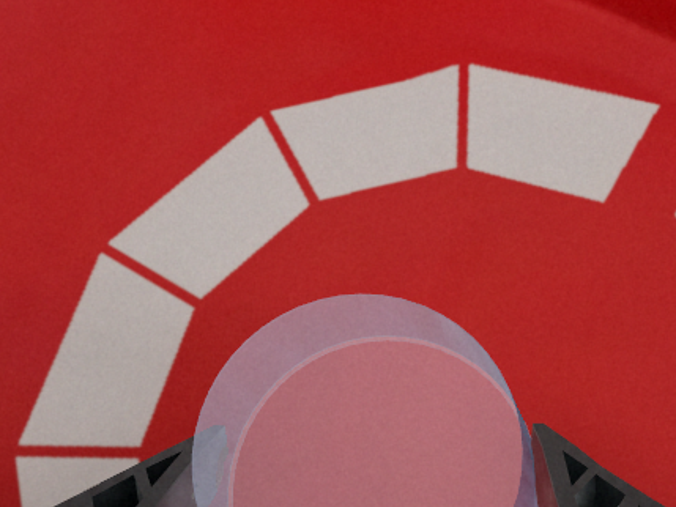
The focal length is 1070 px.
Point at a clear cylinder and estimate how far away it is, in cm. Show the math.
Location: (339, 418)
Edge pixels: (192, 451), (532, 451)
Apparent size = 532 - 192 = 340 px
Actual size ≈ 3.7 cm
Distance = focal length · actual size / apparent size = 1070 · 3.7 / 340 = 11.6 cm
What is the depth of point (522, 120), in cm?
19.0
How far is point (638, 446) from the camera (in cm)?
17.2
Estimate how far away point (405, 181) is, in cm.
18.7
